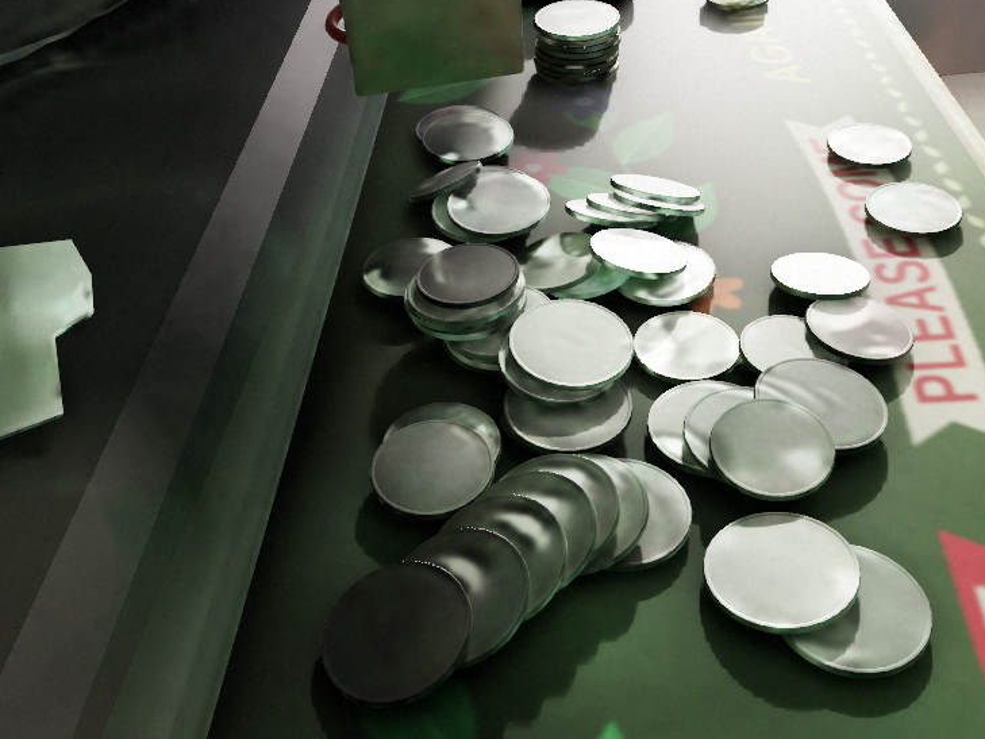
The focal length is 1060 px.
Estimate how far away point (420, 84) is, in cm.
15.4
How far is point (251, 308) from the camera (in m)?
0.208
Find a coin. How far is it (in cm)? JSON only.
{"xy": [408, 462], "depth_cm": 19.5}
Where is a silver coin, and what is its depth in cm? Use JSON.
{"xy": [851, 327], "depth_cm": 21.7}
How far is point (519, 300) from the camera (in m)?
0.217
